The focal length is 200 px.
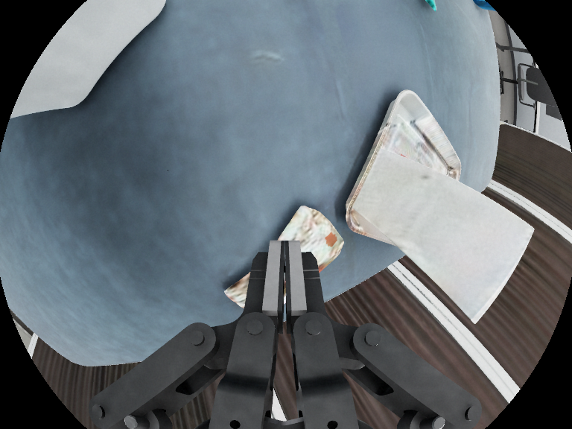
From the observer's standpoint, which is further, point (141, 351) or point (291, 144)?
point (141, 351)

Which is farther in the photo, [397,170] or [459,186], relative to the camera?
[397,170]

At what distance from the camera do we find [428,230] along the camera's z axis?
147mm

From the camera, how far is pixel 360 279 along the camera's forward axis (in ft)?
1.083

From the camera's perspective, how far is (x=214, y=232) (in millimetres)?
193

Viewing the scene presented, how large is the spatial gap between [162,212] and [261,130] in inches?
4.64

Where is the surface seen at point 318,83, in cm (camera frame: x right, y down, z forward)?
(3.0, -12.2, 15.9)

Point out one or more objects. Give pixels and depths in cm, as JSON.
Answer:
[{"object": "white cardboard box", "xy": [422, 202], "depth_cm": 15.7}]

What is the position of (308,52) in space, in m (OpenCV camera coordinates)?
(0.021, -0.147, 0.141)

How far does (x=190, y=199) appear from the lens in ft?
0.557

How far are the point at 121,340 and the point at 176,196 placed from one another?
304 mm

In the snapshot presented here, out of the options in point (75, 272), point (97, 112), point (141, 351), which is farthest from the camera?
point (141, 351)

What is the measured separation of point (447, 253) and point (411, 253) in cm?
3.6

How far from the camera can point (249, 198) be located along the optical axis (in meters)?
0.191

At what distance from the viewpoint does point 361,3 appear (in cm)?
12.1

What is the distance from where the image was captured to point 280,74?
145 millimetres

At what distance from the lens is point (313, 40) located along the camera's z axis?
13.6 cm

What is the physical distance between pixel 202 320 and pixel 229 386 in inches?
10.30
